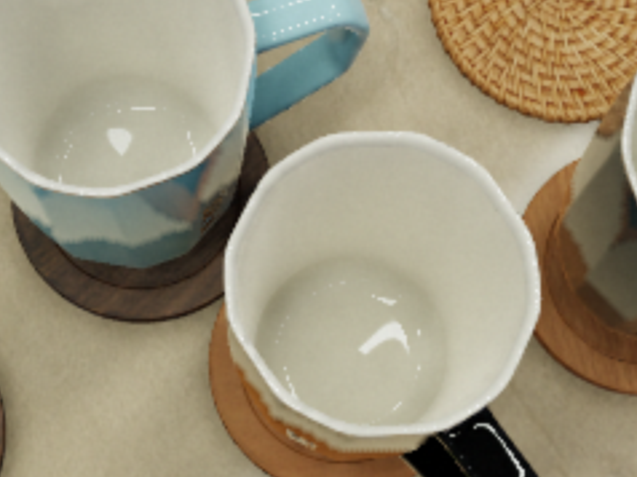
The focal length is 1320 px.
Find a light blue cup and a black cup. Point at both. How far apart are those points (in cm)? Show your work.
Light blue cup: at (145, 148), depth ≈ 45.8 cm
Black cup: at (386, 320), depth ≈ 45.2 cm
Difference in the image plane ≈ 10.2 cm
Depth difference = 45.8 - 45.2 = 0.6 cm
Straight-line distance = sqrt(difference in the image plane^2 + depth difference^2) = sqrt(10.2^2 + 0.6^2) = 10.2 cm
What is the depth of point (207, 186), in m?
0.374
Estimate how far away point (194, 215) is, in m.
0.389
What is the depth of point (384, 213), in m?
0.409
